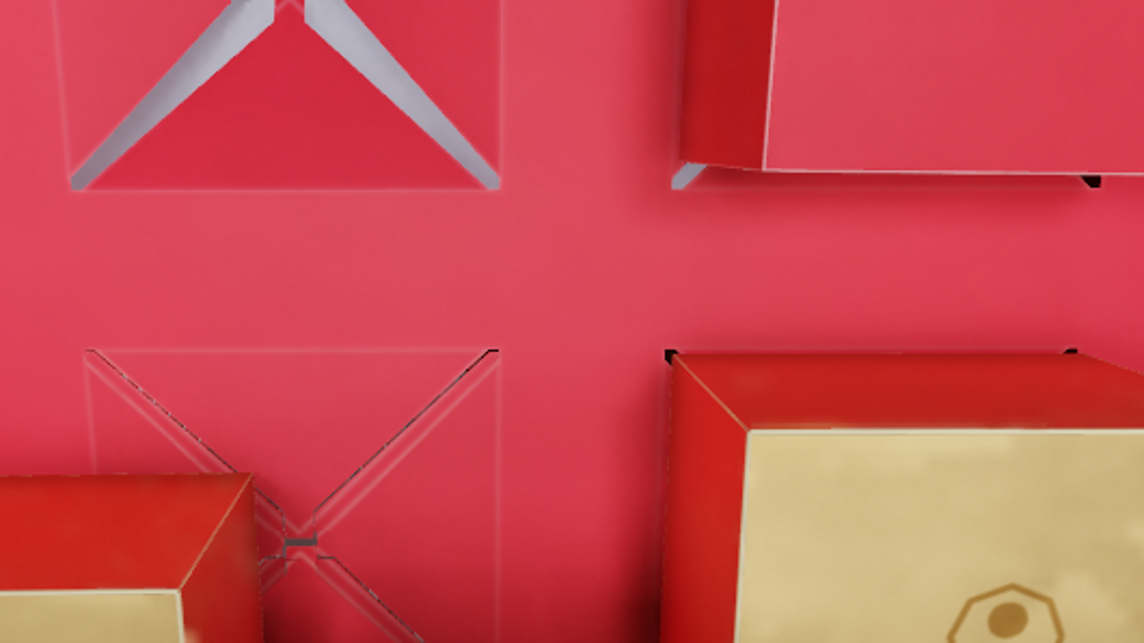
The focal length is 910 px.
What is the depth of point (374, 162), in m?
0.172
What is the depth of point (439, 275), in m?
0.175
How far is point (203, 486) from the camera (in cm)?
17.5
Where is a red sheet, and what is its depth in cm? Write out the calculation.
Position in the image: (357, 488)
Edge pixels: (315, 530), (494, 351)
Apparent span = sqrt((494 - 315)**2 + (530 - 351)**2) = 253 px
Real span ~ 5.2 cm
Depth = focal length * real span / apparent span = 910 * 5.2 / 253 = 18.7 cm
